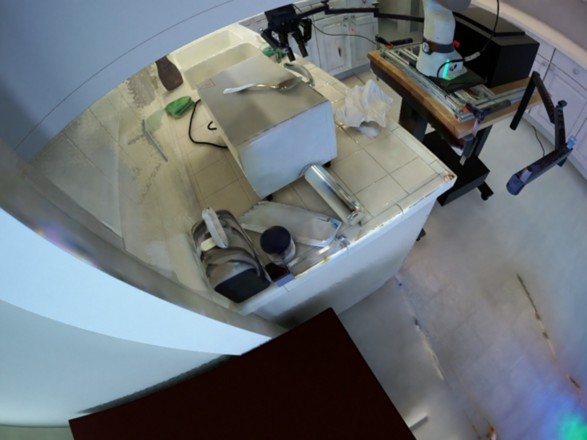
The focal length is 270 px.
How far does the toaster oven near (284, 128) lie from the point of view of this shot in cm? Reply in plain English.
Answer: 50.5 centimetres from the camera.
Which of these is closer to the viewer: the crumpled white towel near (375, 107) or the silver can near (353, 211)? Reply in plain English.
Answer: That's the silver can.
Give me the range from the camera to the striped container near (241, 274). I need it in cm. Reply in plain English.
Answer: Approximately 45.3 centimetres.
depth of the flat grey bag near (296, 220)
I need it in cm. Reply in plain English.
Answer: Close to 58.2 centimetres.
